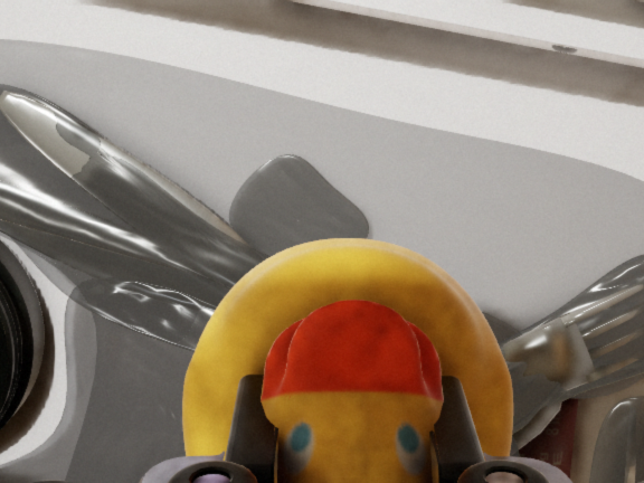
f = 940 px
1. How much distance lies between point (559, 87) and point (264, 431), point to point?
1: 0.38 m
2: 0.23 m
2: 0.23 m
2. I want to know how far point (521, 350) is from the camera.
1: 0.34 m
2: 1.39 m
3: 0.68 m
1: 0.34 m
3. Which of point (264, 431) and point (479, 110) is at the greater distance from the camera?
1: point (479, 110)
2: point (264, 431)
1: point (479, 110)
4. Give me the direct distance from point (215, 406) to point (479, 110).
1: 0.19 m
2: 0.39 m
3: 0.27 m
1: 0.19 m
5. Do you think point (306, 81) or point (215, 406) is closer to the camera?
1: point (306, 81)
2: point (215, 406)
2: point (215, 406)
